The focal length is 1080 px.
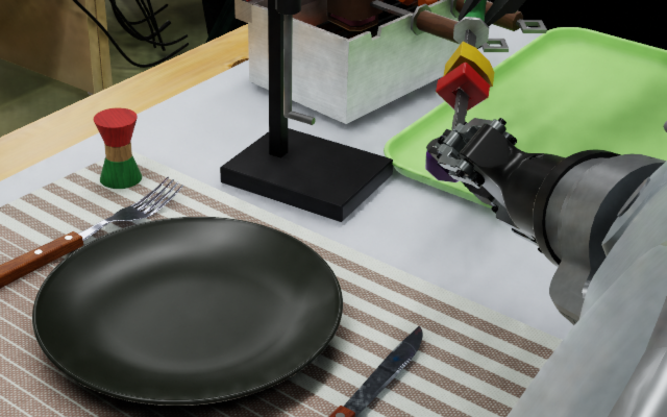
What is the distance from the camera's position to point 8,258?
2.676ft

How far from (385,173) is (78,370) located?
34.2 centimetres

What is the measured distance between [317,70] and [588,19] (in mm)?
1168

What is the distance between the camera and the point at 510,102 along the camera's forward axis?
3.466 ft

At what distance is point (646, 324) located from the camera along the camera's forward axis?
0.131 meters

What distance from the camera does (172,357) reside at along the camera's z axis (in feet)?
2.341

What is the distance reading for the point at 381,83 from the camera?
102.3 cm

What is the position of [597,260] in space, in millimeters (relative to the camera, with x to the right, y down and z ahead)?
(127, 25, 520)

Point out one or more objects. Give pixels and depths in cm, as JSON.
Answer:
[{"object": "steak knife", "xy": [373, 389], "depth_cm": 69.2}, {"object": "red block", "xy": [477, 91], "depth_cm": 80.6}, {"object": "round dark plate", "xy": [244, 313], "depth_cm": 75.6}, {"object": "stand", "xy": [260, 170], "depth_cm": 90.6}, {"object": "hourglass-shaped block", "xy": [110, 122], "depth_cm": 88.0}, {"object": "fork", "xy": [31, 258], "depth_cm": 79.8}]

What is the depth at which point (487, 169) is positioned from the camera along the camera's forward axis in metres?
0.631

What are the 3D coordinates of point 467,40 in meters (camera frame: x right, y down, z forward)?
(0.106, -0.133, 0.856)

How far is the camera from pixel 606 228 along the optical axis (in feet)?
1.699

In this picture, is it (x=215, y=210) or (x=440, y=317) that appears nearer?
(x=440, y=317)

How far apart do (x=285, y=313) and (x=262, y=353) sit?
4.6 centimetres

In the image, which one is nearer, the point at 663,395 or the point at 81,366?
the point at 663,395

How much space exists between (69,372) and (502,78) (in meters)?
0.592

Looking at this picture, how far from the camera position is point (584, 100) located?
106.4cm

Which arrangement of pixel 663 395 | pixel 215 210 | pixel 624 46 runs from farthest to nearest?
pixel 624 46 → pixel 215 210 → pixel 663 395
